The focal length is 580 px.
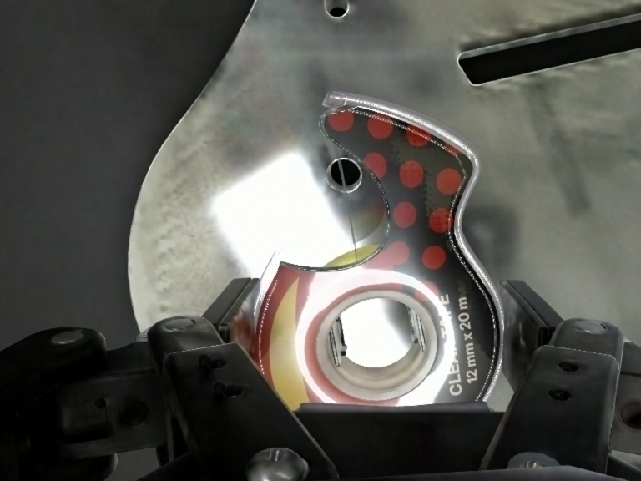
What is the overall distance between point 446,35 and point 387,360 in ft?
0.328

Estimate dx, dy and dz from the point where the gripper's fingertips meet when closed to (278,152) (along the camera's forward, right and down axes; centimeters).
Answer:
(1.5, -2.8, -4.5)

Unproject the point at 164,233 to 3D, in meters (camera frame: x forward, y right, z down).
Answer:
(0.180, -0.047, -0.002)

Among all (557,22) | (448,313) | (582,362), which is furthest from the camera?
(557,22)

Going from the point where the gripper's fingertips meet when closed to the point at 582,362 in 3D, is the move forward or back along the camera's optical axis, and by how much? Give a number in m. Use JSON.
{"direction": "back", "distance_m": 0.079}

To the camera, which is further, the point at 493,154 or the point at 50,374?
the point at 493,154

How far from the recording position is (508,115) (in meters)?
0.166

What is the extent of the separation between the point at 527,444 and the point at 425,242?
0.256ft

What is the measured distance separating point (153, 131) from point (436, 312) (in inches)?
4.41

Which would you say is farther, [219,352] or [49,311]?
[49,311]

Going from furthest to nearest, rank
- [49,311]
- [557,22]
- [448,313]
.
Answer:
[49,311]
[557,22]
[448,313]

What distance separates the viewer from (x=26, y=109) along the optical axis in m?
0.194

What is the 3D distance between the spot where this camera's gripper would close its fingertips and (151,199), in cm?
7.6

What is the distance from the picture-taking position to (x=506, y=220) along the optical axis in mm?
172

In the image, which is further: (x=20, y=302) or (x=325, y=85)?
(x=20, y=302)

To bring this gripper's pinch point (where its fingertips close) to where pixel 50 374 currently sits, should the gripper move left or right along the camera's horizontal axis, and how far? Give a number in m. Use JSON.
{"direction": "left", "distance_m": 0.058}

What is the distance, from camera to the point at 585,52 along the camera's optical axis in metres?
0.179

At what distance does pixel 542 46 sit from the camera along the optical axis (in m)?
0.179

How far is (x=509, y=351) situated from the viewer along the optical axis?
13.5cm

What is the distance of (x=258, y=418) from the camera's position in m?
0.067

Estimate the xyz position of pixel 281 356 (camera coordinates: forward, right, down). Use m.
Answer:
(0.144, -0.009, 0.029)

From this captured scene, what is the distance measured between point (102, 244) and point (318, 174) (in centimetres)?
8.1

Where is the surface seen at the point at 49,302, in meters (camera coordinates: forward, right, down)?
(0.207, -0.093, 0.022)

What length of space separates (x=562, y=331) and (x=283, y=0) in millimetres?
118

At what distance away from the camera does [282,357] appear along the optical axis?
14.4cm

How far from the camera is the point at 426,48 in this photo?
16.4cm
